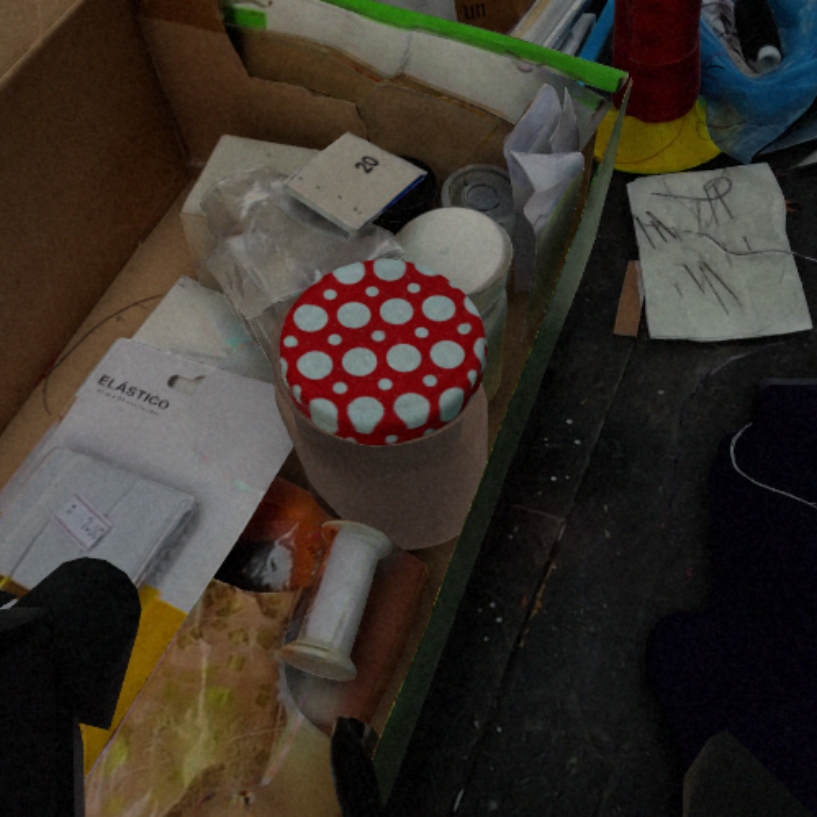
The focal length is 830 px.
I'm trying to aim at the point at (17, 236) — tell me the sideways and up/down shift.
14.5 centimeters to the left, then 9.9 centimeters up
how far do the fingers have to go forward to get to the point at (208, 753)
14.8 centimeters
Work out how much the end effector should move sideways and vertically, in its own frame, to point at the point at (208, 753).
6.0 centimeters to the left, then 6.6 centimeters down
